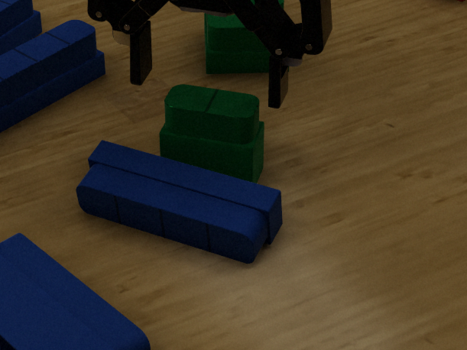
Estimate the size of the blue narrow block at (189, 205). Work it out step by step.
True size ≈ 12.6 cm
Edges: (84, 176), (278, 231)
Size in pixels = sqrt((278 - 84)^2 + (231 - 176)^2) = 202 px
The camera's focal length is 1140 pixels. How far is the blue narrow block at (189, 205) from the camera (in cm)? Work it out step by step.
Distance = focal length * true size / size in pixels = 1140 * 12.6 / 202 = 71.1 cm
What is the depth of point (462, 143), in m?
0.783
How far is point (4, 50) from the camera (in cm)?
89.6
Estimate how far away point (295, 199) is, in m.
0.739
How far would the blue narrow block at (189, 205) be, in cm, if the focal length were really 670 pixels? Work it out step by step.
Distance = focal length * true size / size in pixels = 670 * 12.6 / 202 = 41.8 cm
